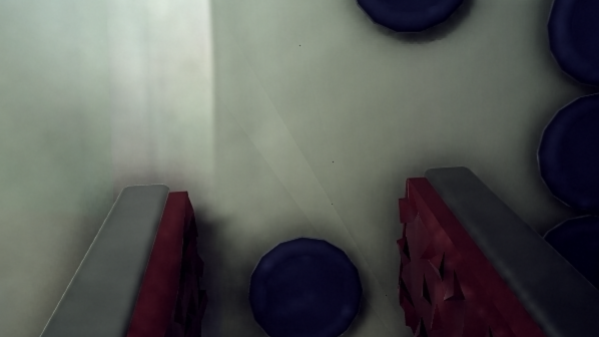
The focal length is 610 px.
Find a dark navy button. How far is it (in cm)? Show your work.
Pixel: (301, 292)
Edge pixels: (250, 305), (359, 278)
Size in the image = √((359 − 250)² + (305 − 278)²) = 112 px
True size ≈ 1.4 cm
Distance = focal length × true size ÷ size in the image = 610 × 1.4 ÷ 112 = 7.6 cm
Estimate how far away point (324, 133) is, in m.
0.079
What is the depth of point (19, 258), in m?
0.063
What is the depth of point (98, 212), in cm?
7.3
